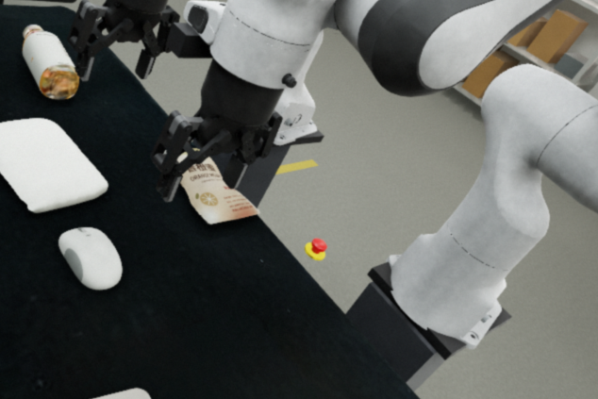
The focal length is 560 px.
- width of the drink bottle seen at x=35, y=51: 2.8in.
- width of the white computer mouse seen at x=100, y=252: 2.3in.
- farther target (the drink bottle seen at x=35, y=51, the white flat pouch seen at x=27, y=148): The drink bottle.
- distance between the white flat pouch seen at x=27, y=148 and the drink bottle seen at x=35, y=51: 9.3in.
